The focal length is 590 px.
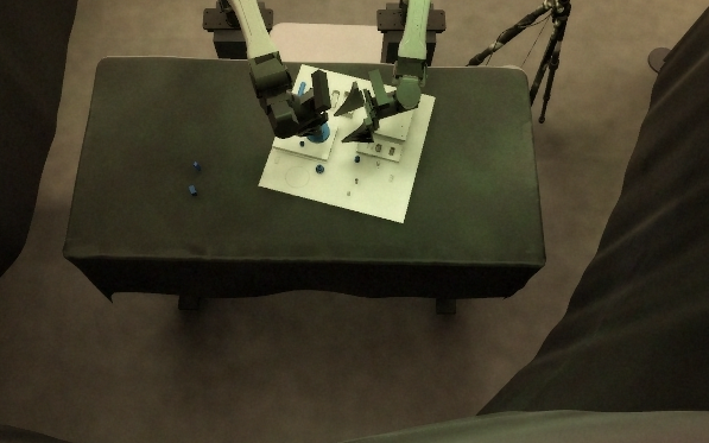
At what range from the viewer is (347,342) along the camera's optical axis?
83.82 inches

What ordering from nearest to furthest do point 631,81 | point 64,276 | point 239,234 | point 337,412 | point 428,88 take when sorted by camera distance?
point 239,234
point 428,88
point 337,412
point 64,276
point 631,81

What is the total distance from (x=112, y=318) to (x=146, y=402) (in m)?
0.329

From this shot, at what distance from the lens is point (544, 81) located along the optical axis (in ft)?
8.302

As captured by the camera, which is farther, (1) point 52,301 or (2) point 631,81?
(2) point 631,81

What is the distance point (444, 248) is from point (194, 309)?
1.073 meters

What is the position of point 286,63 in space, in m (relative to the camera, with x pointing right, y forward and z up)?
(-0.190, 1.652, 0.443)

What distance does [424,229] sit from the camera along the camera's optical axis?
149.3 centimetres

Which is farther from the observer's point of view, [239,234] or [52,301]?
[52,301]

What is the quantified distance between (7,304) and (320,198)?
1382 mm

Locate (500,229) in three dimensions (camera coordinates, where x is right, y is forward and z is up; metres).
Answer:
(0.373, 1.497, -0.021)

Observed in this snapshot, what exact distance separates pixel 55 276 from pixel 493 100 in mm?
1684

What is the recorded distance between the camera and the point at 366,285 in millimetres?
1618

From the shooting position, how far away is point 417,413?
6.724 feet

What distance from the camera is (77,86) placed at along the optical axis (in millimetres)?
2472

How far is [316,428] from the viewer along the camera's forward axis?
2027 mm

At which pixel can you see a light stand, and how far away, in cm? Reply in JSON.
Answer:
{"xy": [563, 12], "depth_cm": 153.8}

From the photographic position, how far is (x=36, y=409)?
2031mm
